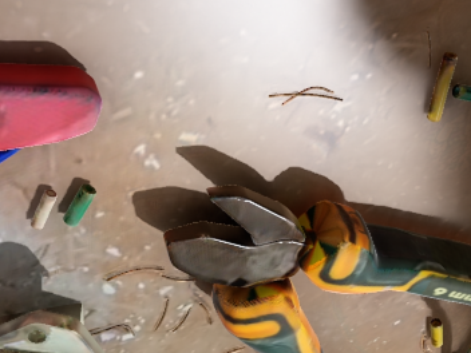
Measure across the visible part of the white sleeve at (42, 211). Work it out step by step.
True span ≈ 1.2 cm
Edges: (34, 229), (52, 190)
Apparent span = √((52 - 34)² + (229 - 190)²) = 43 px
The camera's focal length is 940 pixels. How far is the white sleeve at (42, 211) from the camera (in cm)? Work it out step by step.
Distance from the camera = focal length × true span / apparent span = 940 × 1.2 / 43 = 26.2 cm
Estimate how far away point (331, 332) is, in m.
0.330
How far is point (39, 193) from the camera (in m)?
0.250
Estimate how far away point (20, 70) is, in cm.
21.8
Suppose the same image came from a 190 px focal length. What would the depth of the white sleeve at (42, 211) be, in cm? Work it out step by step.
Distance from the camera = focal length × true span / apparent span = 190 × 1.2 / 43 = 5.3 cm
